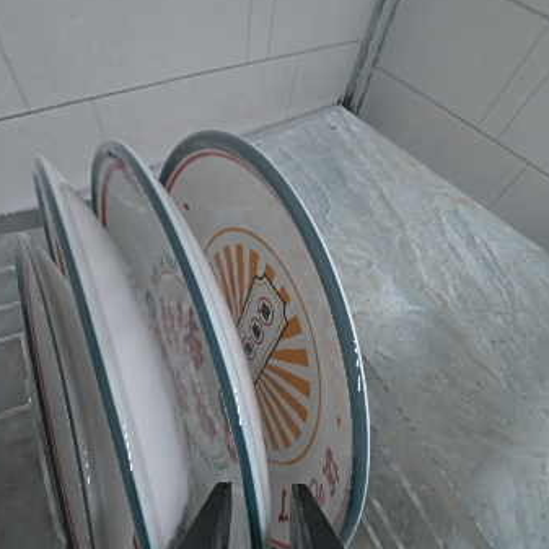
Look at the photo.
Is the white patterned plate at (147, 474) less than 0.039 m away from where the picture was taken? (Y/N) N.
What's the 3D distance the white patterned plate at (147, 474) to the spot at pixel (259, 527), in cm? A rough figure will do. 3 cm.
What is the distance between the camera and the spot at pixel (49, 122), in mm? 351 mm.
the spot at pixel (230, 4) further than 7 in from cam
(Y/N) Y.
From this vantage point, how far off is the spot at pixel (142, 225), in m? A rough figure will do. 0.15 m.
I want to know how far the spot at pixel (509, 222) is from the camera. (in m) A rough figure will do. 0.57 m.
